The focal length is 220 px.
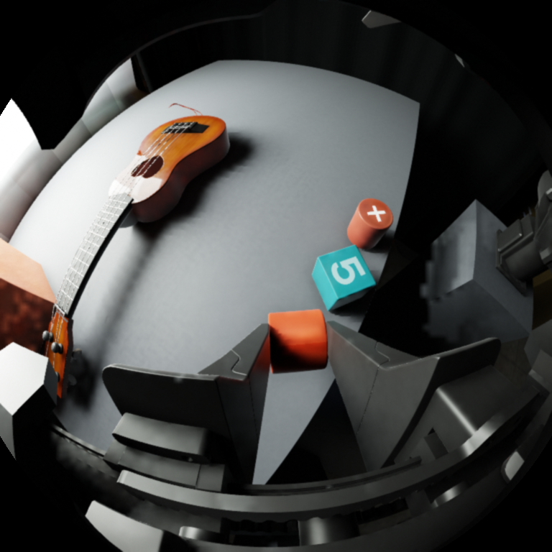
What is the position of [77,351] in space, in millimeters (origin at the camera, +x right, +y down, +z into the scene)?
(-177, 68, 132)

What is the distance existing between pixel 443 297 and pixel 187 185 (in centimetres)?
31.9

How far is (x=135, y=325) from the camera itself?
0.491 ft

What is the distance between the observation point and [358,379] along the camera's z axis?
0.068m

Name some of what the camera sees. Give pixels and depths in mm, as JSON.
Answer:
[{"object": "orange brown guitar", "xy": [175, 167], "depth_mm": 174}, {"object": "teal cube", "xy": [332, 282], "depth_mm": 127}, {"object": "red cylinder block", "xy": [308, 333], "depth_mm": 102}]

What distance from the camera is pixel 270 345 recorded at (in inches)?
3.95

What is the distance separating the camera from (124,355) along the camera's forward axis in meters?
0.140

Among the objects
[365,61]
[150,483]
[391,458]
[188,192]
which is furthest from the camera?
[365,61]

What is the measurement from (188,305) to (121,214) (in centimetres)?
10.1

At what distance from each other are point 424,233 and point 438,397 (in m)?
1.068

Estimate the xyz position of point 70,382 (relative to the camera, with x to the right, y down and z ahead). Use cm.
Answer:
(-18.4, 9.5, 11.8)

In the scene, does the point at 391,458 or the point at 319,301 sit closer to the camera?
the point at 391,458

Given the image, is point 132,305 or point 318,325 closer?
point 318,325

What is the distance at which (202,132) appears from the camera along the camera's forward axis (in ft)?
0.628

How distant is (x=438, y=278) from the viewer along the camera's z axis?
0.242 metres

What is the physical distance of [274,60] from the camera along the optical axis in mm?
511

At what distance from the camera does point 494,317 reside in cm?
16.7

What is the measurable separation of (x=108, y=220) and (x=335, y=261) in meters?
0.188
